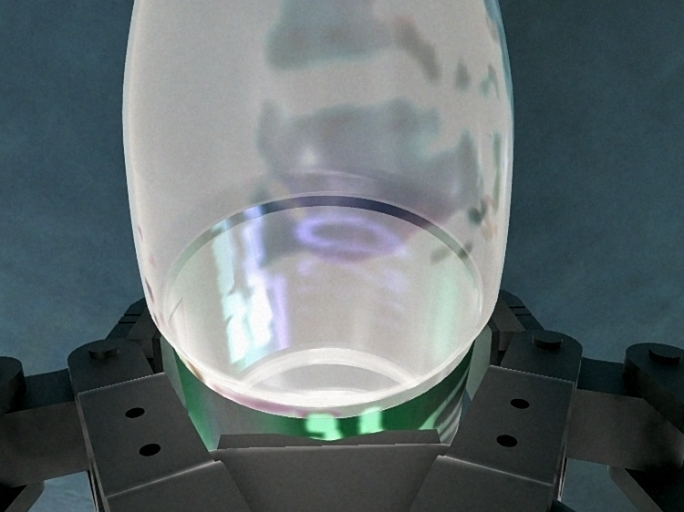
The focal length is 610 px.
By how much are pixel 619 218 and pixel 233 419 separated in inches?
5.17

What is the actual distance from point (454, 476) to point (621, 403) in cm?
5.2

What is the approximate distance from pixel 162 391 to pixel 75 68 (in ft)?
0.33

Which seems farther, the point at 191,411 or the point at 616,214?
the point at 616,214

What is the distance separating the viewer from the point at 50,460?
0.10m

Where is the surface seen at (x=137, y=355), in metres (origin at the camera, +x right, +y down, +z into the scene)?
(-0.035, 0.017, 0.106)

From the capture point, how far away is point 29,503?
0.10m

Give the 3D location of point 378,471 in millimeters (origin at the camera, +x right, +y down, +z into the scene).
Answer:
(5, 27, 78)

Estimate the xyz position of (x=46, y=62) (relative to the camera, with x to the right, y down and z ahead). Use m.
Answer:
(-0.072, -0.048, 0.150)

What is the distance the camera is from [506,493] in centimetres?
6.1

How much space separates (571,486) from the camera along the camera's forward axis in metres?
0.27

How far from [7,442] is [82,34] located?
0.10 meters

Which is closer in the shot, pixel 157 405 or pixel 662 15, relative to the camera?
pixel 157 405

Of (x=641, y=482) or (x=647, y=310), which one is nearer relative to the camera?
(x=641, y=482)

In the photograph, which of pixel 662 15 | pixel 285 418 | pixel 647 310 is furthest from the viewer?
pixel 647 310

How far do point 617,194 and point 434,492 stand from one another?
140 millimetres

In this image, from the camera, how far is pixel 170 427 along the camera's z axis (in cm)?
7.7

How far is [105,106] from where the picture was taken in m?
0.16

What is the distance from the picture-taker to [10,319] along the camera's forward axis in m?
0.20

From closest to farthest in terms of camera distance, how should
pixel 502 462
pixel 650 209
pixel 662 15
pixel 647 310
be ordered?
pixel 502 462 < pixel 662 15 < pixel 650 209 < pixel 647 310

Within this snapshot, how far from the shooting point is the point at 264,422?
4.08 inches

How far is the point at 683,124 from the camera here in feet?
0.53

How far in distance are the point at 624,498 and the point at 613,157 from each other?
0.595 ft
